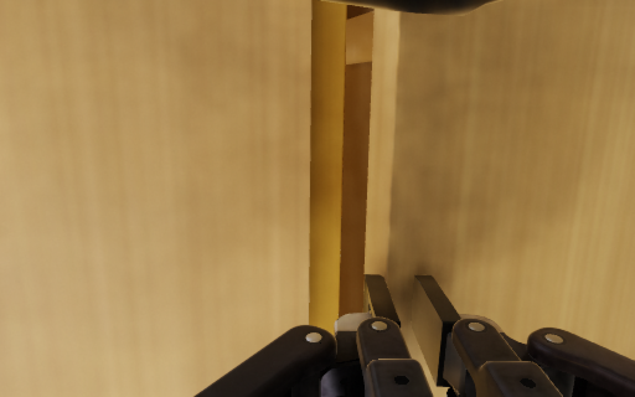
Is the closest approach of the TCP's axis to the spot at pixel (564, 310) within 4 centimetres? Answer yes or no. No
Distance between end-effector fingertips and the spot at pixel (506, 261), in cm? Use a full sentence. Measured at the fingertips, my distance to the spot at pixel (506, 261) is 5.2 centimetres.
Test item: indicate whether the spot at pixel (243, 83) is located left or right of the gripper. Use a full sentence. To reach the spot at pixel (243, 83), the hand has to go left.
How far forward is the spot at pixel (564, 310), measured from the fingertips along where the gripper points, in cm? Use a full sentence. Along the tool axis, the spot at pixel (564, 310) sits beyond the tool tip by 3.4 centimetres.
How far must I push the gripper forward so the fingertips line up with the spot at pixel (243, 83), in cm? Use a full sentence. In the gripper's forward direction, the gap from the tips to the spot at pixel (243, 83) measures 1.1 centimetres.
